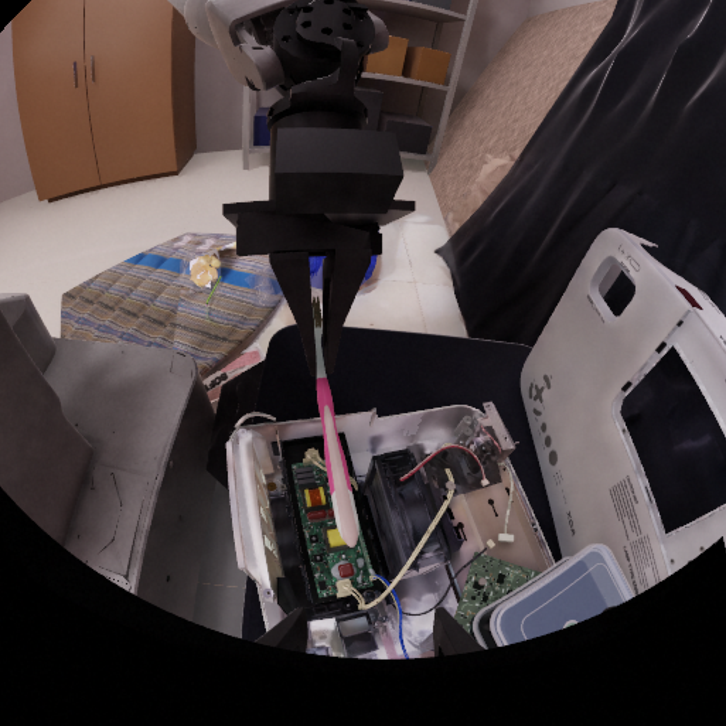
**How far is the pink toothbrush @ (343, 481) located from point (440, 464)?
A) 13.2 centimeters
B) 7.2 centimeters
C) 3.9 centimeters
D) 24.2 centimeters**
A)

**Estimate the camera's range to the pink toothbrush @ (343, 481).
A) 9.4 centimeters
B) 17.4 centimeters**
B)

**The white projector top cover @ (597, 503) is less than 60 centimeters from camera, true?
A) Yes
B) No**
A)

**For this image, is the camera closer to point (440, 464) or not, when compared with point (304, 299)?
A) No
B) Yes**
A)

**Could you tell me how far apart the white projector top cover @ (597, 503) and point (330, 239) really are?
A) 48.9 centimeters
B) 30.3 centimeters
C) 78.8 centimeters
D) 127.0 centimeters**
B)

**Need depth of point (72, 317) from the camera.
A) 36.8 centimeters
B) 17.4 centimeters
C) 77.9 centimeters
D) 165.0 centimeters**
C)

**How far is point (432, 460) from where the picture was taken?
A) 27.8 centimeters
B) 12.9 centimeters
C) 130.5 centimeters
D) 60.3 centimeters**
A)

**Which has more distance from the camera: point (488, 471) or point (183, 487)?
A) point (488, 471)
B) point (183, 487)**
B)

